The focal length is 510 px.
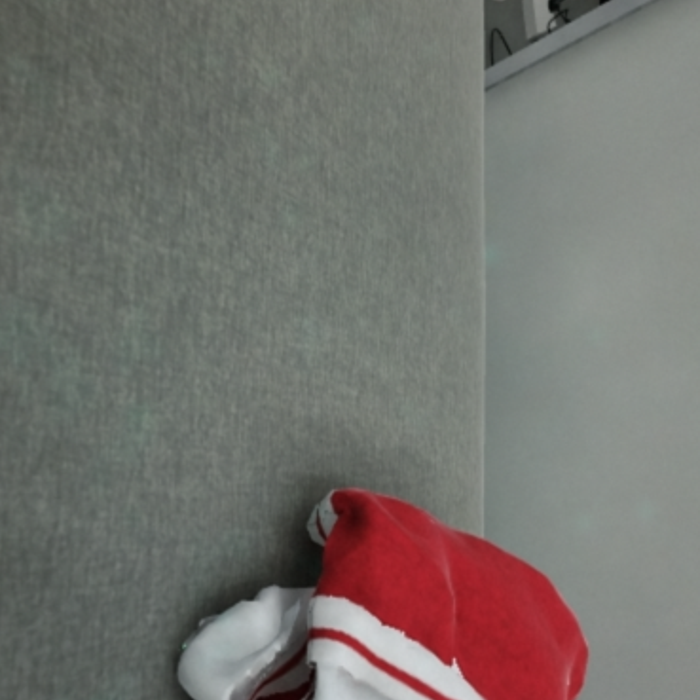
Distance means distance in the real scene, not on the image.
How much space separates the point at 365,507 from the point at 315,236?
0.392 feet

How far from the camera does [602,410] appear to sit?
543 mm

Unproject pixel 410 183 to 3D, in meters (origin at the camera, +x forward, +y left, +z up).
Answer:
(0.311, -0.030, 0.080)

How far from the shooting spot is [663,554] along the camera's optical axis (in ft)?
1.508

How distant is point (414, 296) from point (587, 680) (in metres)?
0.429

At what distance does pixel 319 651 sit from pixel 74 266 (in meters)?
0.130

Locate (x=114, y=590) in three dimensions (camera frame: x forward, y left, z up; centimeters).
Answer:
(13.0, 6.8, -7.1)

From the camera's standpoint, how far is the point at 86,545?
12.8 centimetres

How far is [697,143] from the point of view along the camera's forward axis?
0.594m

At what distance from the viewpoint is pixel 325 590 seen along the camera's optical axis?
147 millimetres

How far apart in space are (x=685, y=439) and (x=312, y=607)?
473 mm

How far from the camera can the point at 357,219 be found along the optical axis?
0.850 ft

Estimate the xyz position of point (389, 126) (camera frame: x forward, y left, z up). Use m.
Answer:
(0.300, -0.017, 0.104)

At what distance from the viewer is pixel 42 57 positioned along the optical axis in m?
0.157

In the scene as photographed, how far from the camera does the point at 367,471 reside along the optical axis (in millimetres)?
231

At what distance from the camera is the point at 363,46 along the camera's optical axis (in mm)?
291

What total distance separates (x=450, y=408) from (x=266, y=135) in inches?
7.15
